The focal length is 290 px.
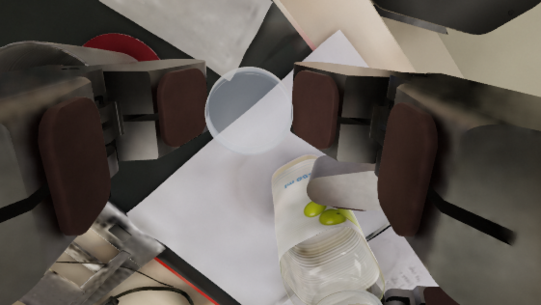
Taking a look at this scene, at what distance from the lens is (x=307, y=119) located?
0.405 feet

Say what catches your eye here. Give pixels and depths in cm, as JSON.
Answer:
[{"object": "grey metal laptop stand", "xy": [136, 254], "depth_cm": 34.5}]

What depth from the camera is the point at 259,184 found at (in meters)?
0.319

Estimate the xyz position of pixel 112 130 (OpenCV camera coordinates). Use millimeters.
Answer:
(-54, -8, 98)

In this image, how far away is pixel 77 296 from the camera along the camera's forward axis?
12.95 inches

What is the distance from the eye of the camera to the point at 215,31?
255 mm

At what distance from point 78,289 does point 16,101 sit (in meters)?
0.359

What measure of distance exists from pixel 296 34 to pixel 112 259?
1.035 feet

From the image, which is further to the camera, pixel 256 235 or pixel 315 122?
pixel 256 235

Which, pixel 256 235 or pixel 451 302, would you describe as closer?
pixel 451 302

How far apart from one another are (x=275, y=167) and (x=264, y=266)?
133 millimetres

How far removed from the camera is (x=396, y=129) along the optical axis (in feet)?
0.234

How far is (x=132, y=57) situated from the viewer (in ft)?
0.834

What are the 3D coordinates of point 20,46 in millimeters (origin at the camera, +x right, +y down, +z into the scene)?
(-146, -62, 164)

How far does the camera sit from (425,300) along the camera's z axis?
0.226m

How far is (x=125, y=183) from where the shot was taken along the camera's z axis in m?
0.313

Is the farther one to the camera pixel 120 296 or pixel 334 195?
pixel 120 296

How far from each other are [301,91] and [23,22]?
276mm
